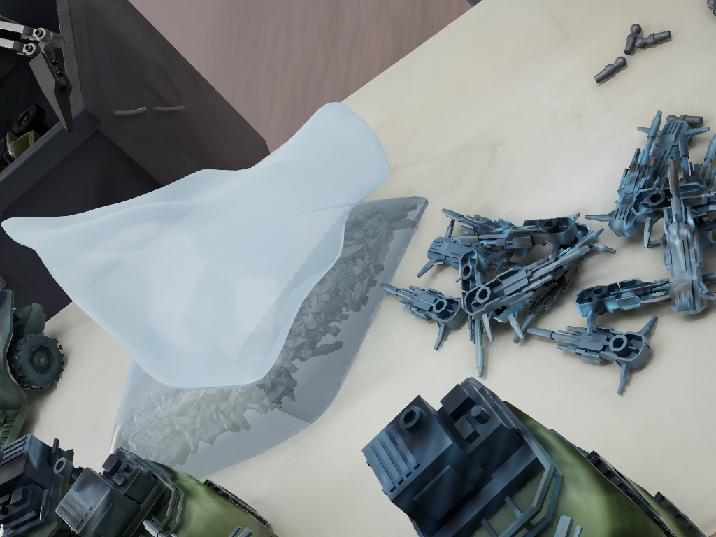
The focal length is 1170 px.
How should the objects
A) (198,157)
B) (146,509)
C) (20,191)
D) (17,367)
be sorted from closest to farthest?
(146,509), (17,367), (20,191), (198,157)

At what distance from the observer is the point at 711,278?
599 mm

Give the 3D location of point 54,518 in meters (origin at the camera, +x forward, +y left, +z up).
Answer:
(0.721, 0.187, -0.154)

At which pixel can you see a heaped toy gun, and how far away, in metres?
(684,177), 0.626 metres

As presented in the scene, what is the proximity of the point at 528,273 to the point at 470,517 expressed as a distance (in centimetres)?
24.1

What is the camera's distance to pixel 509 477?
42.5 centimetres

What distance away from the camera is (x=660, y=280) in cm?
61.7

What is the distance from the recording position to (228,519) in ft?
2.165

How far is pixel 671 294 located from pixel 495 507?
21.7 centimetres

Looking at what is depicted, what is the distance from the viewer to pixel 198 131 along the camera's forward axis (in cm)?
133.3

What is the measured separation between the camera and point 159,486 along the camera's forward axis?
0.668 meters

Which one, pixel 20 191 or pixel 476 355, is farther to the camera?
pixel 20 191

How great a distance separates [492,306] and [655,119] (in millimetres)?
142

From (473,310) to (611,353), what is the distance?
0.092 meters

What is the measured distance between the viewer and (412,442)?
0.433 metres

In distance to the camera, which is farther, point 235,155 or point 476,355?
point 235,155

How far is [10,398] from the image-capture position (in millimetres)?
921

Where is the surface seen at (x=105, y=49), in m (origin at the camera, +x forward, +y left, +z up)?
(1.220, 0.263, 0.229)
